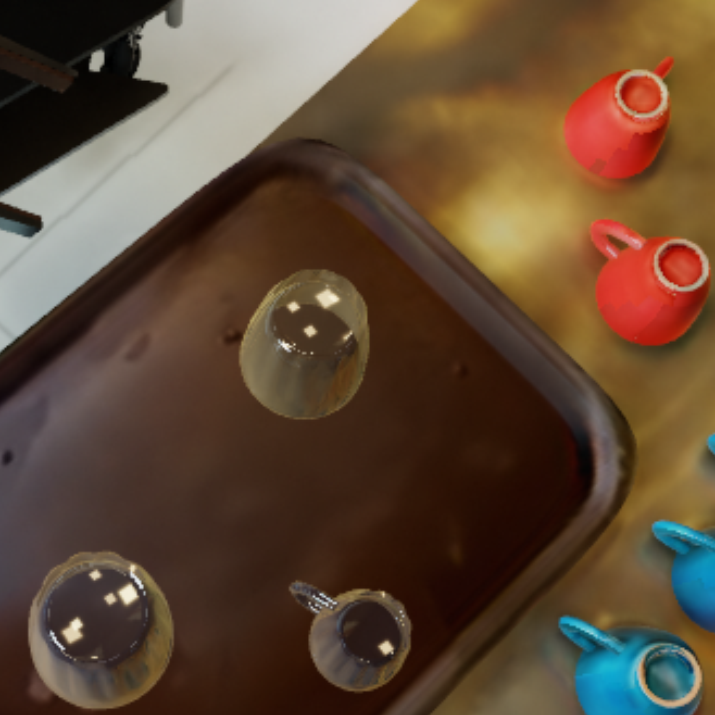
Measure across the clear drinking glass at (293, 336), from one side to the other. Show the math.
True size ≈ 7.0 cm
Edges: (254, 317), (362, 371)
Size in pixels = √((362 - 254)² + (371 - 317)²) = 121 px
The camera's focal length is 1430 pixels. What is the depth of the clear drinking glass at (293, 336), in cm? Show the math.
Depth = focal length × true size / size in pixels = 1430 × 7.0 / 121 = 82.7 cm
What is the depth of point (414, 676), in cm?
78.6
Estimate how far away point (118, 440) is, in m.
0.82
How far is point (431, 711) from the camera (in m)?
0.77
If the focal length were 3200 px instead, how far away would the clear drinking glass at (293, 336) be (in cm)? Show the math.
Depth = focal length × true size / size in pixels = 3200 × 7.0 / 121 = 185.1 cm
